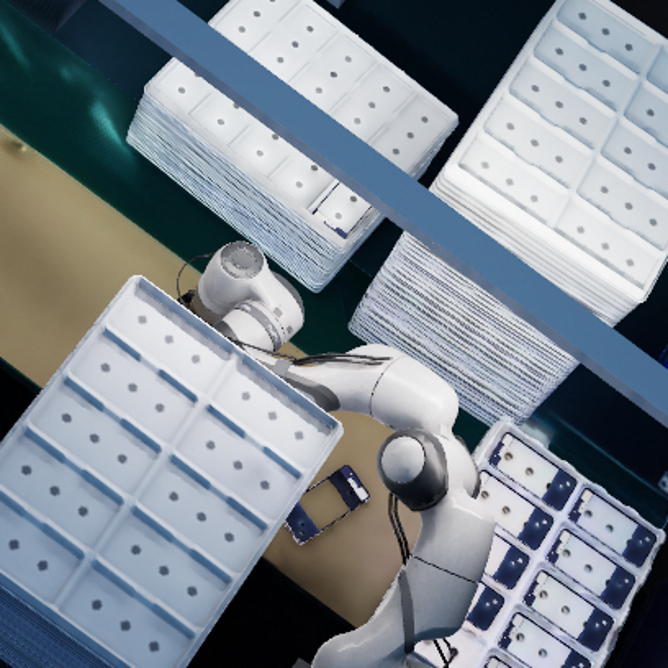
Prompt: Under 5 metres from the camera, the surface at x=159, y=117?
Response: Yes.

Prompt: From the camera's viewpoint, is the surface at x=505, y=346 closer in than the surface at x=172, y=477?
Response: No.

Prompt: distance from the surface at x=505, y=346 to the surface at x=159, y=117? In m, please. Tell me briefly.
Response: Around 0.75 metres.

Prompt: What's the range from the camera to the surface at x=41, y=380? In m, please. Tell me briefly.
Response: 3.04 metres.

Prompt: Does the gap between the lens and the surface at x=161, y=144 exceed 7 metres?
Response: No.

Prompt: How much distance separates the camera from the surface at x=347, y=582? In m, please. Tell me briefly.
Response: Close to 3.07 metres.

